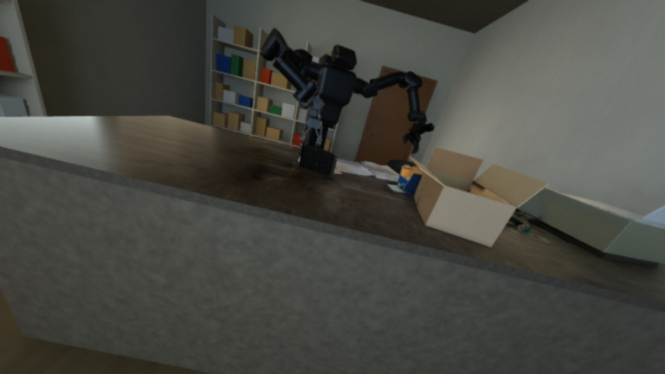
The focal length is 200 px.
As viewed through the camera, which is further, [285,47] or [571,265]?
[285,47]

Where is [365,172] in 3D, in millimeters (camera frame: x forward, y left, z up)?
(1159, -197, 84)

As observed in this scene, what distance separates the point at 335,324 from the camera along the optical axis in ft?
2.427

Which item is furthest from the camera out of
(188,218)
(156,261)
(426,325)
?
(426,325)

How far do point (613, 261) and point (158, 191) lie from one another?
1688 millimetres

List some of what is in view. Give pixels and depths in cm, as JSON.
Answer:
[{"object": "cardboard box", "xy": [481, 222], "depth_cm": 63.9}, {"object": "open white spiral notebook", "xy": [358, 170], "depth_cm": 119.0}, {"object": "blue card file box", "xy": [414, 179], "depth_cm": 95.0}]

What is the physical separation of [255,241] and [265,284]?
0.590 feet

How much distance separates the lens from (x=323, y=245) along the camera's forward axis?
618 millimetres

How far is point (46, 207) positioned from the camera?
2.012 feet

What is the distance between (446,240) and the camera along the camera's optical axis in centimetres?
62.4

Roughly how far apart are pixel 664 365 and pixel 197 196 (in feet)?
5.776

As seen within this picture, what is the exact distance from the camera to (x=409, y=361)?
79.7cm

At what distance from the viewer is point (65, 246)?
2.180 ft

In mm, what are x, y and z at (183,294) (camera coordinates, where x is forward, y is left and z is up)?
(720, 549, -396)

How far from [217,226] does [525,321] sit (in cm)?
110.1

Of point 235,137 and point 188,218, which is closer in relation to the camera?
point 188,218

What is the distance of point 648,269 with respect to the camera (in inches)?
32.21

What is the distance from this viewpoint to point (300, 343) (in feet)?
2.580
